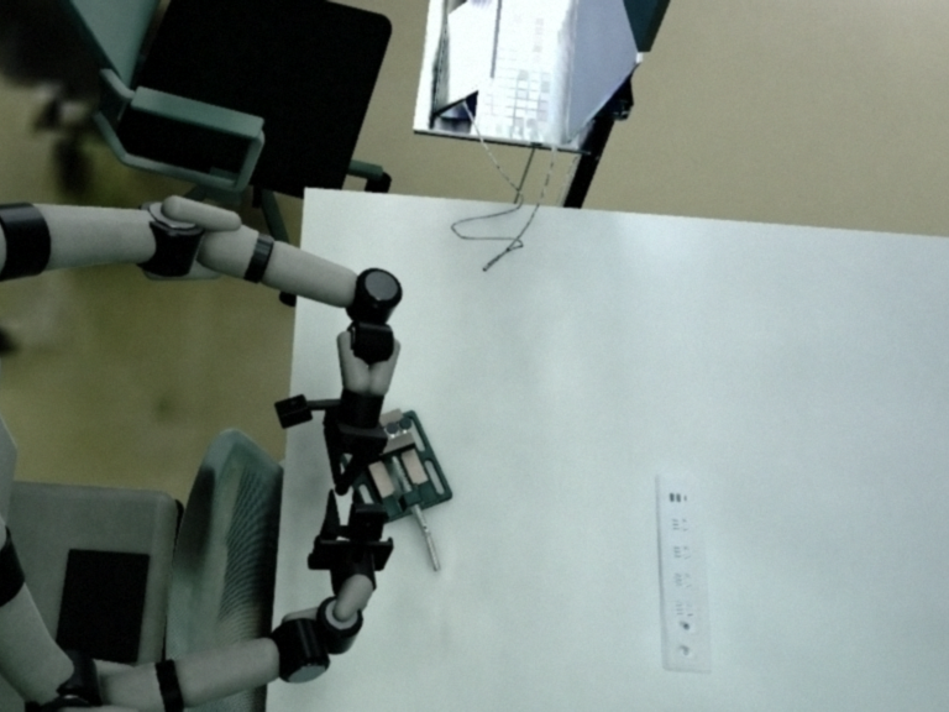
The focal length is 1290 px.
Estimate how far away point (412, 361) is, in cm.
200.3
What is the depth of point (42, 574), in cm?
237.9
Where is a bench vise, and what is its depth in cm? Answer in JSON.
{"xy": [376, 487], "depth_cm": 189.3}
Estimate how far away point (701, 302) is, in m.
2.070
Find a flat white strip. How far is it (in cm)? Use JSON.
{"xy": [688, 600], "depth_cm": 186.6}
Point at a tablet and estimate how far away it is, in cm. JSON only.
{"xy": [471, 38], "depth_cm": 203.9}
